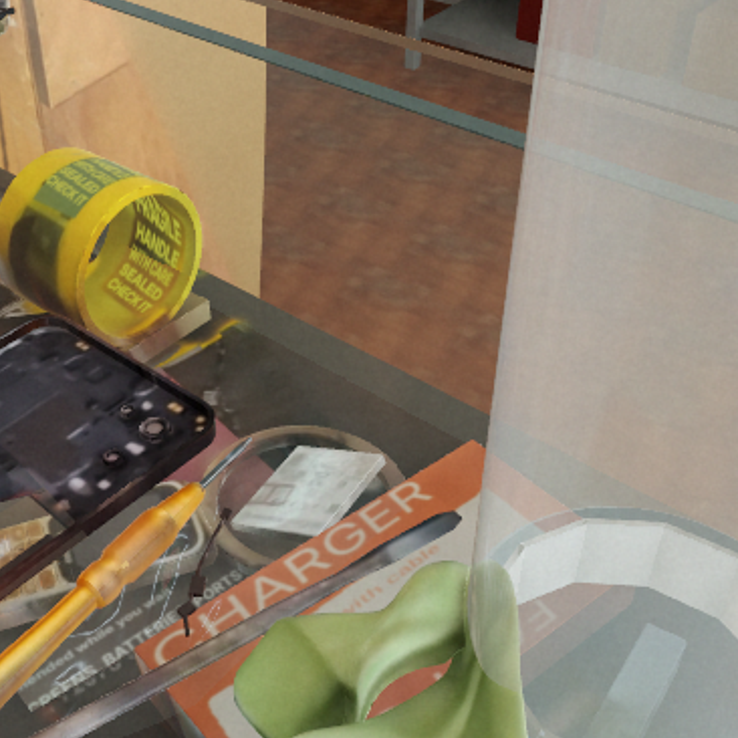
Is point <289, 734> nearer to the camera than the clear plastic jar at <736, 226>, or the other way round?
(1) point <289, 734>
(2) the clear plastic jar at <736, 226>
-> 2
Could you estimate how far point <65, 422> is from the camera?
(1) 27.9 cm
(2) 13.0 cm
(3) 6.0 cm
-> 1
What is the distance between the camera and point <7, 7>?
(1) 146.1 cm
(2) 48.7 cm
(3) 84.4 cm
-> 2
How far is point <273, 668> from where the picture was taken?
(1) 21.9 cm
(2) 14.6 cm
-> 1
Can you measure point <7, 7> to the clear plastic jar at <736, 226>?
(1) 44.8 cm
(2) 27.7 cm
-> 1
Please report the distance between the lens and point <188, 513>.
(1) 13.1 cm
(2) 25.2 cm
(3) 6.8 cm
-> 2
